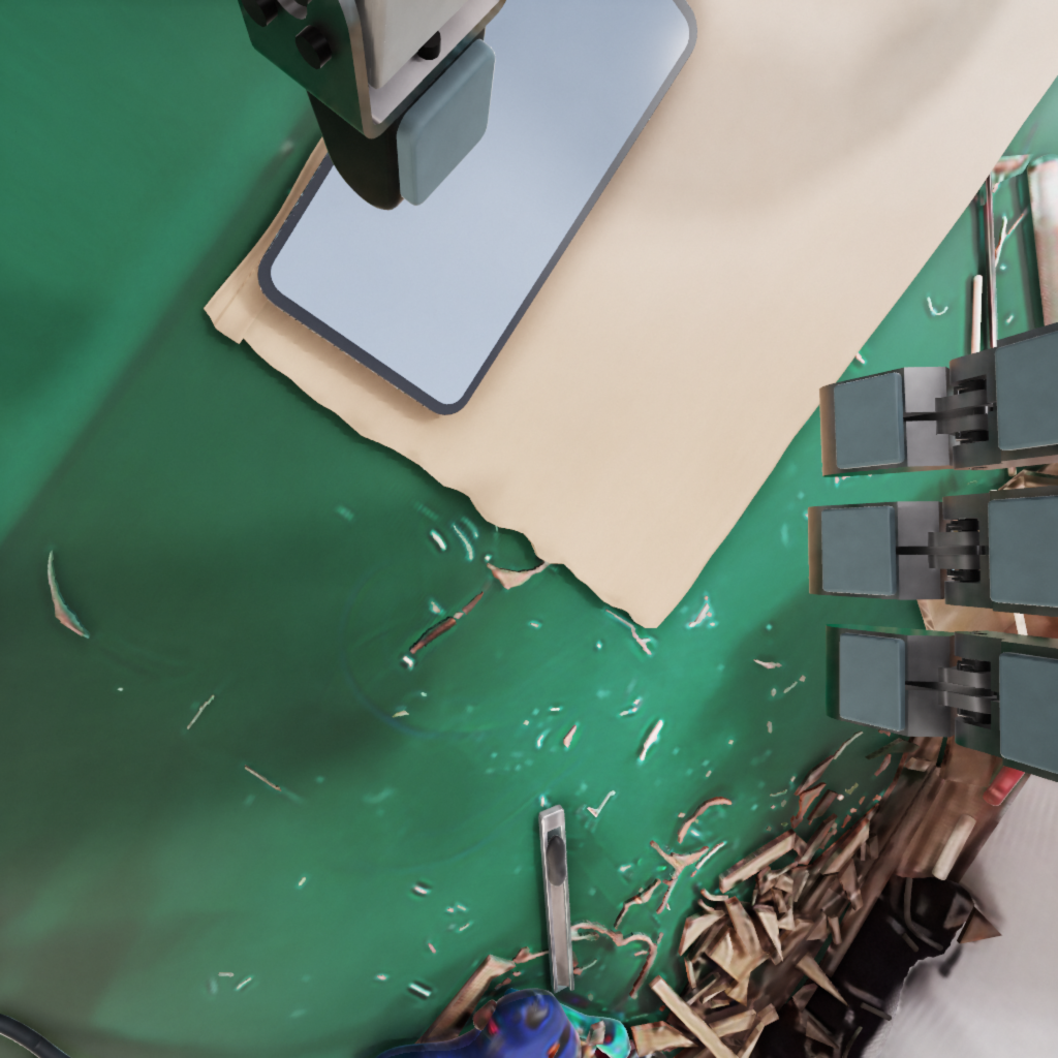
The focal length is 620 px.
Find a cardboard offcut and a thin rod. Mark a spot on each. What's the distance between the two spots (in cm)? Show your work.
Cardboard offcut: at (729, 881), depth ≈ 37.6 cm
Thin rod: at (988, 242), depth ≈ 30.8 cm
Gap in the image plane ≈ 37.2 cm
Depth gap = 37.6 − 30.8 = 6.8 cm
Distance = √(gap in the image plane² + depth gap²) = √(37.2² + 6.8²) = 37.8 cm
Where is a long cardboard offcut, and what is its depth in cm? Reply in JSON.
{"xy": [657, 988], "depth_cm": 37.4}
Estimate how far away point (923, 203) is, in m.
0.28
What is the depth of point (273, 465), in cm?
20.4
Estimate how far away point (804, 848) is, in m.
0.40
